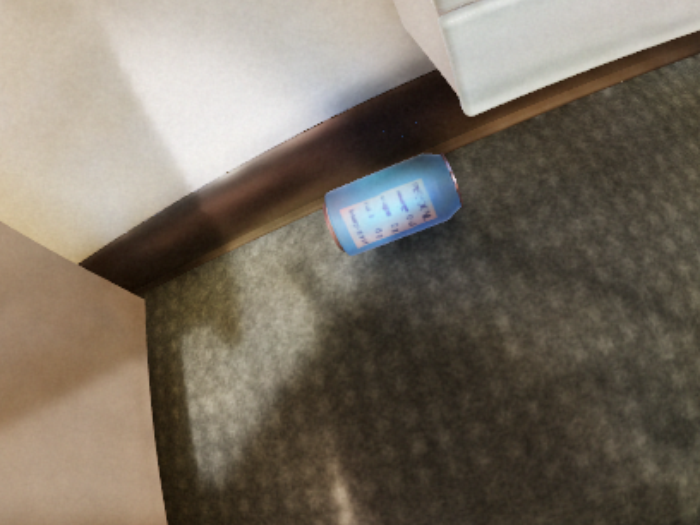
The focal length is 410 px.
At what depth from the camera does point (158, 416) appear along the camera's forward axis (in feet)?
1.37

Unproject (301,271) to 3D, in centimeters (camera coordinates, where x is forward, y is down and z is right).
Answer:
(43.1, 1.0, -5.1)

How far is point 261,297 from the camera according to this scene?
43.6 cm

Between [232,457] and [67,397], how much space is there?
180mm

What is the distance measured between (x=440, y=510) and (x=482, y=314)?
168 millimetres

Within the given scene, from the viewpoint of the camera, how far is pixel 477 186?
39.8cm

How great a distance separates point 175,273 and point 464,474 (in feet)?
1.33

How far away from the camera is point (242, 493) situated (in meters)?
0.35

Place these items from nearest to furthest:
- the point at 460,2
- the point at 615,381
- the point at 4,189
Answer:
the point at 460,2
the point at 615,381
the point at 4,189

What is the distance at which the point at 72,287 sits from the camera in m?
0.29

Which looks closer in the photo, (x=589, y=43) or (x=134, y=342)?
(x=589, y=43)

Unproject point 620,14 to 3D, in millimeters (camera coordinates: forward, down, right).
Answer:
(176, -143, 161)

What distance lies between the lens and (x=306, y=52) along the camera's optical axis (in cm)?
29.9

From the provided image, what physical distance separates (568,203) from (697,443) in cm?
24.6

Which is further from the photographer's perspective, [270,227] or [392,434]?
[270,227]

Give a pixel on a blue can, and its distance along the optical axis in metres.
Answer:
[405,198], 0.350 metres

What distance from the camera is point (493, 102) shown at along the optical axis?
22.2cm

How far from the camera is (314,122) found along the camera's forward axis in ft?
1.19
